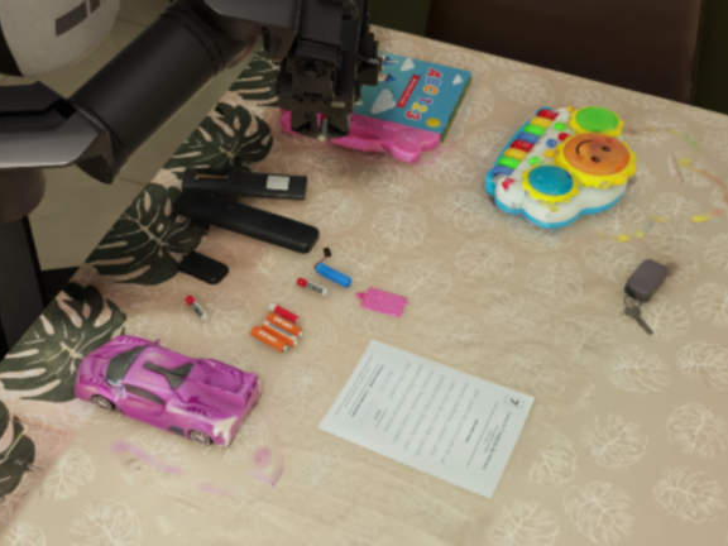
Out of the purple toy car at <169, 382> and the black remote at <196, 175>, closest to the camera is the purple toy car.
The black remote at <196, 175> lies at a distance from the colourful toy piano at <583, 171> of about 1.8 feet.
Depth-wise, of the spot at <690, 42> and the white paper sheet at <441, 400>, the nearer is the white paper sheet at <441, 400>.
The z-distance from the camera to the spot at <12, 118> is 3.0 feet.
